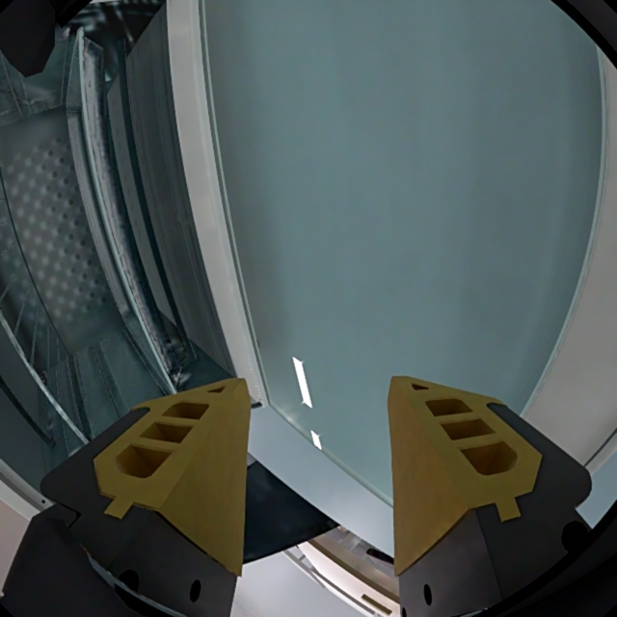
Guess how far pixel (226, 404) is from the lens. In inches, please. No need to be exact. 3 inches from the camera.
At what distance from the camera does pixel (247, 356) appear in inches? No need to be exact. That's 8 inches.
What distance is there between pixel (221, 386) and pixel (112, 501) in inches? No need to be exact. The distance is about 2 inches.
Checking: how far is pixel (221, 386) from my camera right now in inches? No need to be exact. I'd say 3 inches.
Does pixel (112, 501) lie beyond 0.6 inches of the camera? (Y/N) Y
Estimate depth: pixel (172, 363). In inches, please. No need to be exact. Looks like 9 inches.
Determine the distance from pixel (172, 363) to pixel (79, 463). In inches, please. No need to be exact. Approximately 8 inches.
